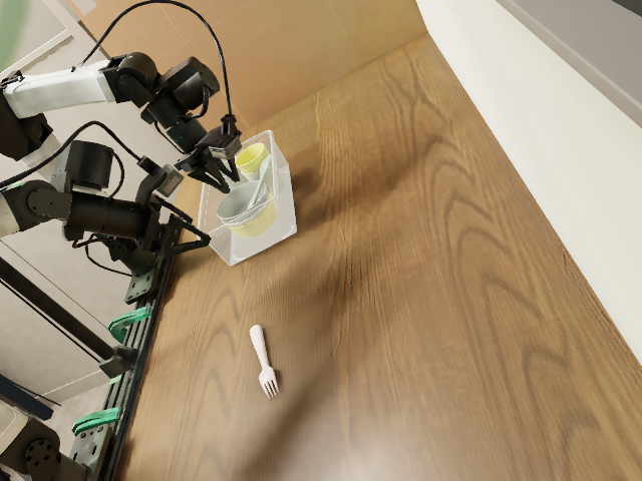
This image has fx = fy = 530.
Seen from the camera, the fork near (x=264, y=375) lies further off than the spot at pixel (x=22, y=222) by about 0.110 m.
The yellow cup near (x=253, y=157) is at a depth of 1.189 m.
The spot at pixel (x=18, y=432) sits 0.692 m from the camera.
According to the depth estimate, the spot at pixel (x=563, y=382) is 0.581 m from the camera.
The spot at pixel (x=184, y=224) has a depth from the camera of 0.795 m.
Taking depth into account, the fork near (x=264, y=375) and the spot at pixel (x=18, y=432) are 0.332 m apart.
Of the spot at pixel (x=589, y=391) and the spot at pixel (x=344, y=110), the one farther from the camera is the spot at pixel (x=344, y=110).
